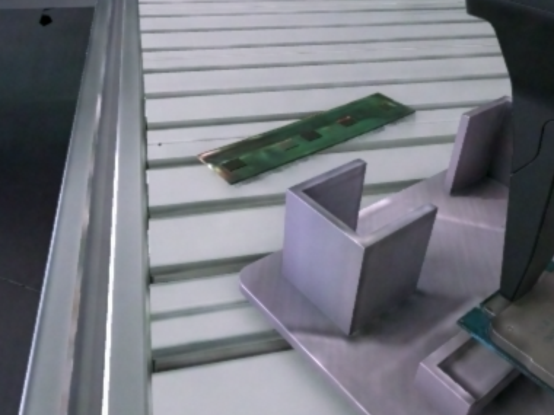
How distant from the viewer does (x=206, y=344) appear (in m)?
0.180

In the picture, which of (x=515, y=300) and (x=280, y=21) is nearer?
(x=515, y=300)

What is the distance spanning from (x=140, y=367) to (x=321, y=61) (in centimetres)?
27.9

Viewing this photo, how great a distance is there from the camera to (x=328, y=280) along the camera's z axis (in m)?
0.170

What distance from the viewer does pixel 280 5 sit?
49.5 centimetres

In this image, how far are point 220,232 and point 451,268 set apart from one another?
0.094m

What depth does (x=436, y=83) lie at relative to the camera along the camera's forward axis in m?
0.360

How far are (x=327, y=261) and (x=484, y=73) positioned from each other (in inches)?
10.83

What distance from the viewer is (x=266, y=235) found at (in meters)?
0.225

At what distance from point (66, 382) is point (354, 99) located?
23.8 centimetres

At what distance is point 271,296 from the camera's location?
186mm

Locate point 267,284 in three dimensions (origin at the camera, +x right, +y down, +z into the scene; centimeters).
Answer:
(-0.3, 2.8, 19.1)

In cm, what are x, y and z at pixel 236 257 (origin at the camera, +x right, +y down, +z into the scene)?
(-1.6, 2.0, 21.4)

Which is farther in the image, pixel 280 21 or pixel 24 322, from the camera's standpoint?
pixel 24 322

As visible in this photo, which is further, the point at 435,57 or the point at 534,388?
the point at 435,57

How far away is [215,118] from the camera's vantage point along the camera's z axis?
0.310m

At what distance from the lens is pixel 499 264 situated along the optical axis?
202mm
